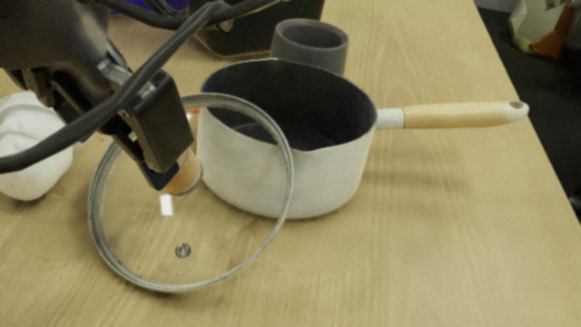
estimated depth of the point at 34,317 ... 392 mm
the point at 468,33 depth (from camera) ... 980 mm
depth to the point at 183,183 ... 414 mm
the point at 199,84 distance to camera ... 693 mm
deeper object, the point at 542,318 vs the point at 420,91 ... the point at 420,91
